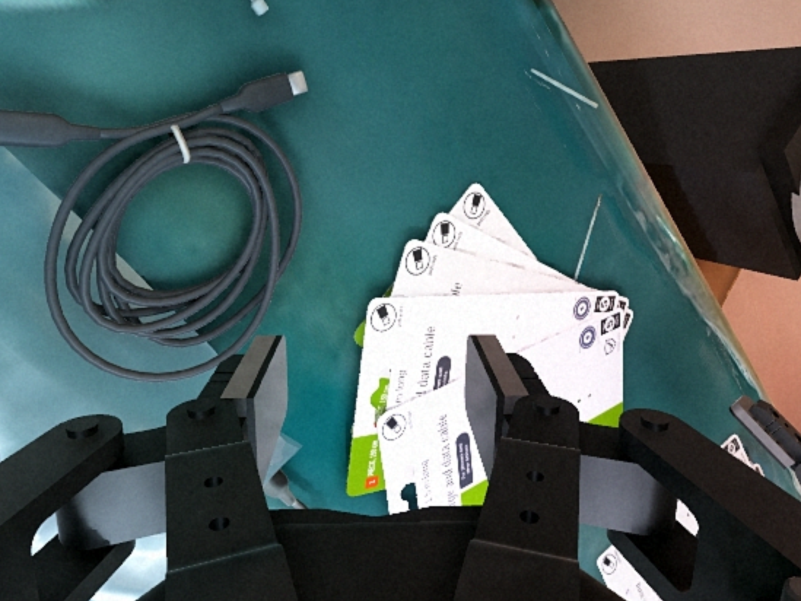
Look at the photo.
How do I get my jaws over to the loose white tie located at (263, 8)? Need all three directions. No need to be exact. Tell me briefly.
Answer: You'd move 4 cm left, 10 cm up and 10 cm forward.
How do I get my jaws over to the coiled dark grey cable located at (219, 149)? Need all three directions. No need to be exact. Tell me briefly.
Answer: You'd move 6 cm left, 5 cm up and 9 cm forward.
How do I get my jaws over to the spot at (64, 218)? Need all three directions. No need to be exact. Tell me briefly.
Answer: You'd move 10 cm left, 3 cm up and 6 cm forward.
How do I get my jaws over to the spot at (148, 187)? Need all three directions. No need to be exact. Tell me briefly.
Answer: You'd move 8 cm left, 4 cm up and 8 cm forward.
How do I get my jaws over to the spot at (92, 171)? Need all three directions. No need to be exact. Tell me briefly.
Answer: You'd move 9 cm left, 5 cm up and 6 cm forward.
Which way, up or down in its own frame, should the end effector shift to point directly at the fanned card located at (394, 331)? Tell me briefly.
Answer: It's down.
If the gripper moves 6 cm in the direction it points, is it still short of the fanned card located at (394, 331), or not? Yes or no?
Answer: yes
